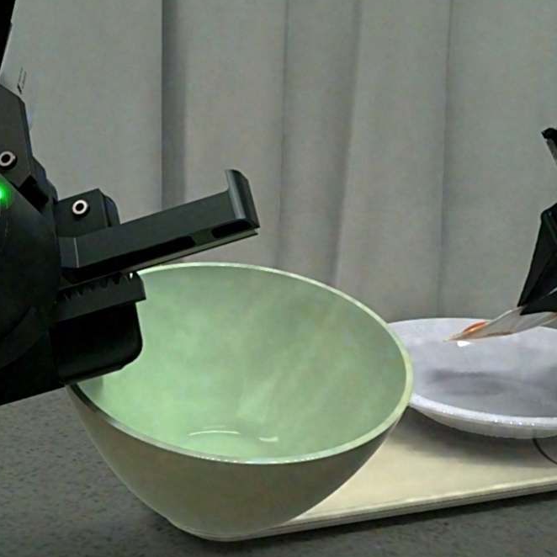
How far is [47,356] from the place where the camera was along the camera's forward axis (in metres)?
0.33

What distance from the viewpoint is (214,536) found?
1.478 feet

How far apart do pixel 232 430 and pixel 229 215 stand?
0.16 m

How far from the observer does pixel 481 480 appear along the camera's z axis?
541 mm

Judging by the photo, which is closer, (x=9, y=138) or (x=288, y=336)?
(x=9, y=138)

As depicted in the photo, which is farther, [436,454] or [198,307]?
[436,454]

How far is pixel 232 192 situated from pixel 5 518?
29.6 cm

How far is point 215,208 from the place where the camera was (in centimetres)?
26.5

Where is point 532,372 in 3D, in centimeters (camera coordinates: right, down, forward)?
(19.8, 7.3, 70.5)

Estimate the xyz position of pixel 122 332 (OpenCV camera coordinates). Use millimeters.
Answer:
(-49, 17, 279)

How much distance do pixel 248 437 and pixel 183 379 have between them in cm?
3.8

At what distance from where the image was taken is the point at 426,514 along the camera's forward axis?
50.4cm

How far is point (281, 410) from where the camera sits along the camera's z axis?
394mm

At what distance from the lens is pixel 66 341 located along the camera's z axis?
28.1cm

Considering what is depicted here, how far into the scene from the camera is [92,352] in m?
0.28

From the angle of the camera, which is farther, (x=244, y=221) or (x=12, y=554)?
(x=12, y=554)

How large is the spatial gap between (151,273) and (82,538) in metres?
0.17
